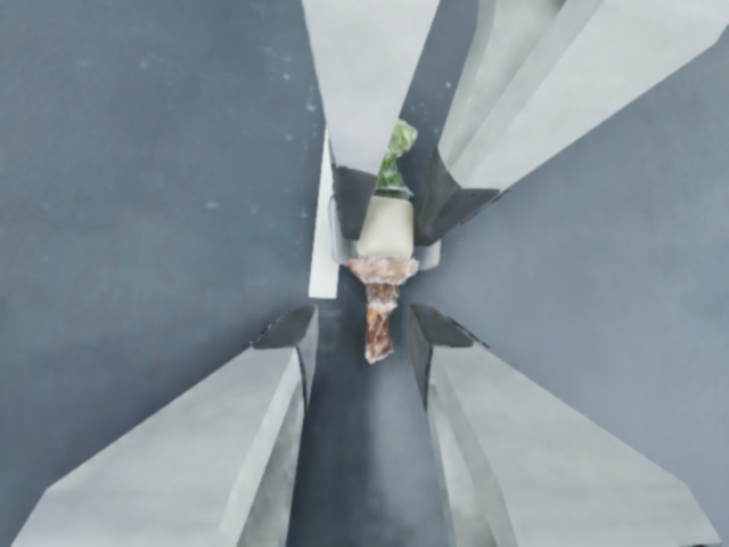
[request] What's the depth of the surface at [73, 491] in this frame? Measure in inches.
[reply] approx. 2.5in
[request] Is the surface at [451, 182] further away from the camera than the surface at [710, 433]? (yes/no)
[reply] no
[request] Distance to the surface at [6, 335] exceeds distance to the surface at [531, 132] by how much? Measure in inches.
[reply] approx. 0.9in
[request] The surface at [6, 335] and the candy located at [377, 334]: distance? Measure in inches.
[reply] approx. 3.7in
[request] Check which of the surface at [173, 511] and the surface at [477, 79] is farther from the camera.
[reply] the surface at [477, 79]
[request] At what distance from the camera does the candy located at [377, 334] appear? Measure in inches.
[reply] approx. 5.3in
